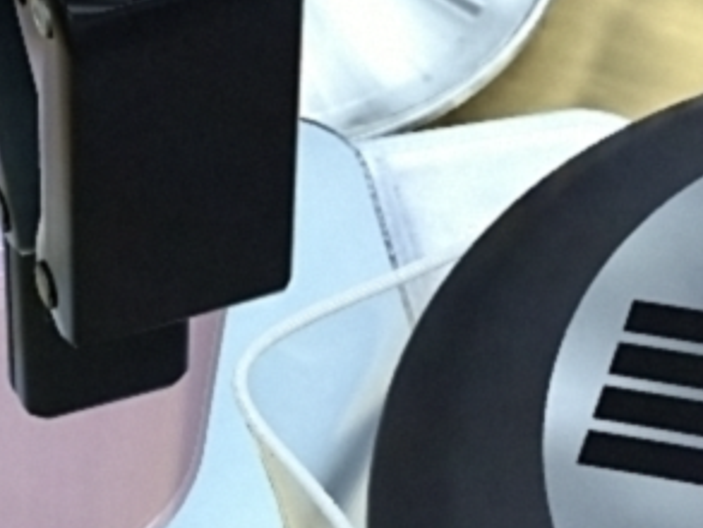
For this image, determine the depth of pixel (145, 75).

54.6 centimeters.

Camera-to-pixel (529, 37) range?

82.3 centimeters.

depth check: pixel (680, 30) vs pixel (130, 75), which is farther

Pixel (680, 30).

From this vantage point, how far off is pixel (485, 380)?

48.5 centimeters.

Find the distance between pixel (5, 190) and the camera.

59.4 centimeters.

